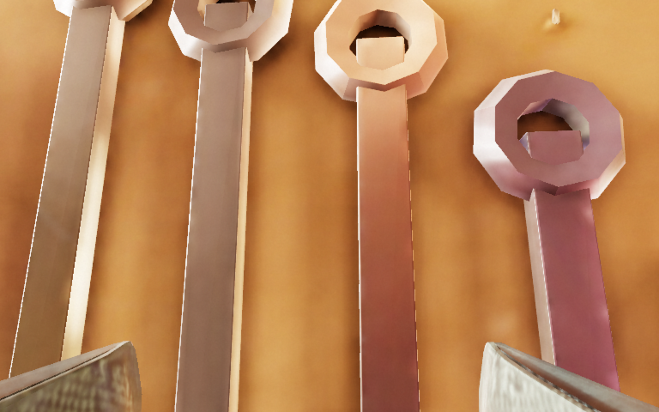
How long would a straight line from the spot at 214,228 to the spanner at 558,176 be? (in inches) Roughly 6.4 in.
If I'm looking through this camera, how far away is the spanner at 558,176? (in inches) Roughly 7.6 in.
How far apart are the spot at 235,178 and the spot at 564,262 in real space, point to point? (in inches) Roughly 6.2 in.
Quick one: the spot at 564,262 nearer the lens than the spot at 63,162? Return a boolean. True
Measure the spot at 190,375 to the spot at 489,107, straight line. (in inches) Roughly 7.4 in.
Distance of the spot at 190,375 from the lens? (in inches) Roughly 7.4 in.
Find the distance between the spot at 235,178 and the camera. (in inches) Roughly 8.2 in.
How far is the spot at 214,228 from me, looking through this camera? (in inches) Roughly 8.0 in.
